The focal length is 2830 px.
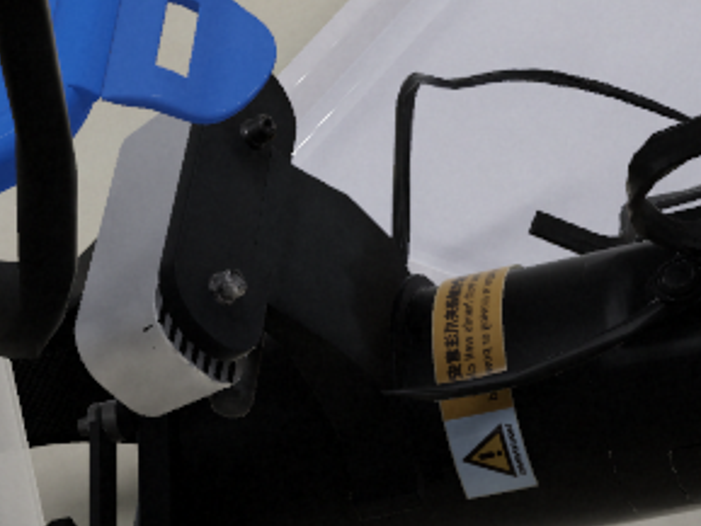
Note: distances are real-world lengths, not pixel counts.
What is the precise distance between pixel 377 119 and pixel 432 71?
0.082 feet

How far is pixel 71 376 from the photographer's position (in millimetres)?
653

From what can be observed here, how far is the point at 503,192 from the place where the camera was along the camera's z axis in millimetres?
755

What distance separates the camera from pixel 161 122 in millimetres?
571

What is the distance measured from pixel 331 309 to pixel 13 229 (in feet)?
0.728

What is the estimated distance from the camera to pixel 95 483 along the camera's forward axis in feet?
1.915

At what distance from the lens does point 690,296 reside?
55.8 cm

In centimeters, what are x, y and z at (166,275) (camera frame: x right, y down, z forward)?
(-3.4, 0.2, 52.7)

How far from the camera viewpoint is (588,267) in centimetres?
57.8

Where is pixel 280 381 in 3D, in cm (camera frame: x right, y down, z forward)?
(-1.5, 2.5, 58.7)

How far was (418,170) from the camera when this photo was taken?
0.764 meters

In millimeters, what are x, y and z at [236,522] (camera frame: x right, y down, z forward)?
(-24, 54, 589)

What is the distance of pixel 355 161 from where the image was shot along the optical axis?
2.525 feet

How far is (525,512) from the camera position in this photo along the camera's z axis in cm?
57.8

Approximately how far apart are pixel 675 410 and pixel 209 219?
10.0 centimetres

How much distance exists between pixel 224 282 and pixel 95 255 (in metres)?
0.034
